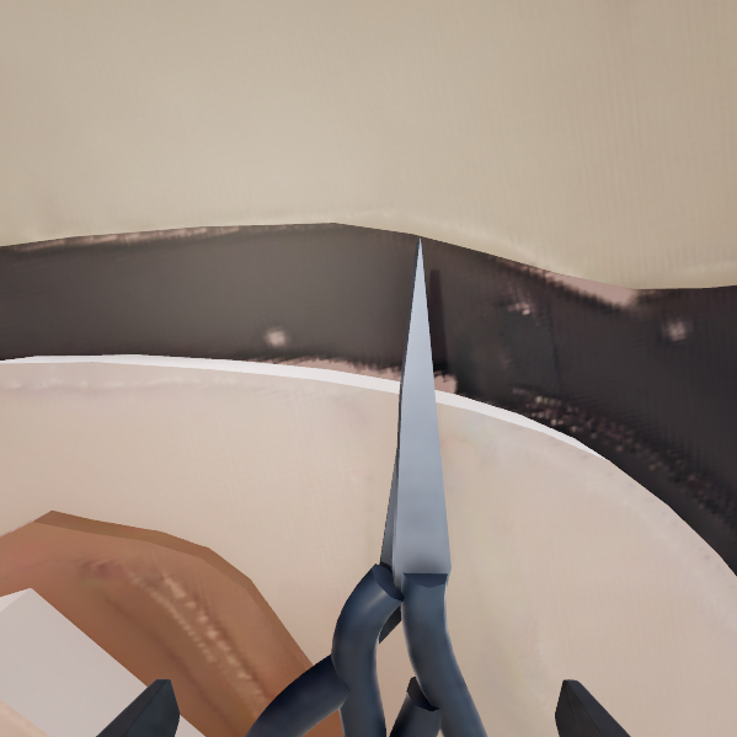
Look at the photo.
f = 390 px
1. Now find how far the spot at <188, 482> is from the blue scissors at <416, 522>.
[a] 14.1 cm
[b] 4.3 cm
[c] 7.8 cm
[c] 7.8 cm
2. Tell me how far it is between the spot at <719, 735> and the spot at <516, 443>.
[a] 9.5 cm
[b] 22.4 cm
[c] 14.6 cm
[c] 14.6 cm
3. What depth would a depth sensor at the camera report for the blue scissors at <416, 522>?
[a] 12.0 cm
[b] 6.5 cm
[a] 12.0 cm
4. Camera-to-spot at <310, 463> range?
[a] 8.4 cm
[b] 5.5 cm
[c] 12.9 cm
[c] 12.9 cm
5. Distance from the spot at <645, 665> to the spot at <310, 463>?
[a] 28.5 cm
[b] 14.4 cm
[b] 14.4 cm
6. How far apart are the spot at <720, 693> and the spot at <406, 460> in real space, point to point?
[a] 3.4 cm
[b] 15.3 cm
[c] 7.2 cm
[b] 15.3 cm
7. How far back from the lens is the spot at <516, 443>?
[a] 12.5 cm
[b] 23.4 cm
[a] 12.5 cm
